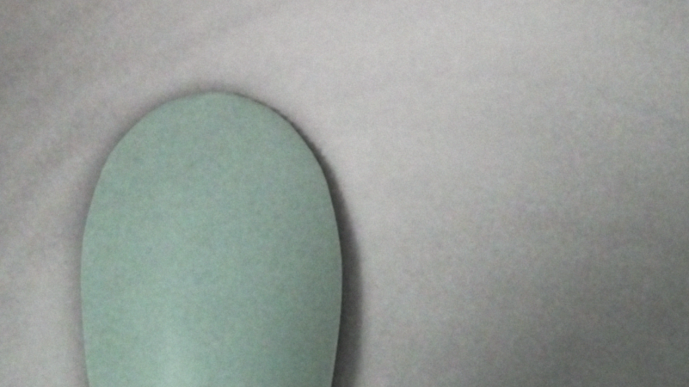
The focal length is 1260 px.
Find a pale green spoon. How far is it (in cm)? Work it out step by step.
Position in the image: (225, 360)
Edges: (80, 266), (341, 266)
Apparent size = 341 - 80 = 261 px
Physical size ≈ 3.7 cm
Distance from the camera = focal length * physical size / apparent size = 1260 * 3.7 / 261 = 17.9 cm
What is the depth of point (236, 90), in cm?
19.2
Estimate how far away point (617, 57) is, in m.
0.19
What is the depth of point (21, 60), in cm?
18.4
